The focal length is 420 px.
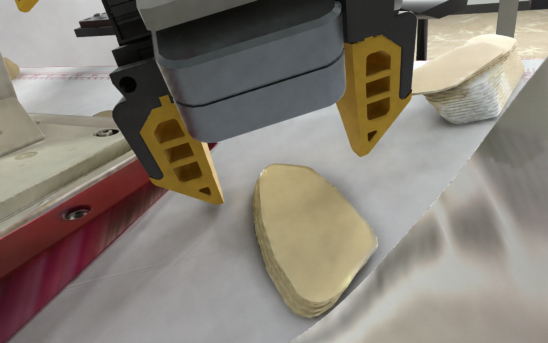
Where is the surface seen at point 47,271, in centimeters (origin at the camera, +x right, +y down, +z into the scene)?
(-9.0, 4.0, 16.6)

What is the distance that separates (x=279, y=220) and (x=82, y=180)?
0.376 feet

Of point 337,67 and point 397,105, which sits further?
point 397,105

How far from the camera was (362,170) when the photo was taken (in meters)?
0.211

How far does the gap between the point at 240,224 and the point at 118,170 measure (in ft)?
0.298

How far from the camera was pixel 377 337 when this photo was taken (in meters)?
0.075

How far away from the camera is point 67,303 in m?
0.164

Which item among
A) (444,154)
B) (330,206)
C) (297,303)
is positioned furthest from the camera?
(444,154)

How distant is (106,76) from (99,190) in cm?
27.6

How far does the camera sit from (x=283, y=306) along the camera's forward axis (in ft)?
0.477

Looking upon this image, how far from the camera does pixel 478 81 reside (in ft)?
0.779

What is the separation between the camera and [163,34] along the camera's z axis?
0.307ft

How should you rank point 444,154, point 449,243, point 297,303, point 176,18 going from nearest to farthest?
point 449,243 < point 176,18 < point 297,303 < point 444,154

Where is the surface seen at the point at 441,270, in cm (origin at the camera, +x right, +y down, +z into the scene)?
(2.7, 1.6, 6.7)

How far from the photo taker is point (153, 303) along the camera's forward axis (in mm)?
157

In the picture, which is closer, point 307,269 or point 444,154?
point 307,269

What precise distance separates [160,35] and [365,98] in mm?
106

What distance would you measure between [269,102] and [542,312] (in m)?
0.065

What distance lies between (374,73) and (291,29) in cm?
9.3

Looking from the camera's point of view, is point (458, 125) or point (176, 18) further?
point (458, 125)

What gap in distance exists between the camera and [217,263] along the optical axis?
6.69 inches

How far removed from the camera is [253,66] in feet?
0.290

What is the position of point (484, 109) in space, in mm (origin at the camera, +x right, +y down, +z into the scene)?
(117, -35, 233)
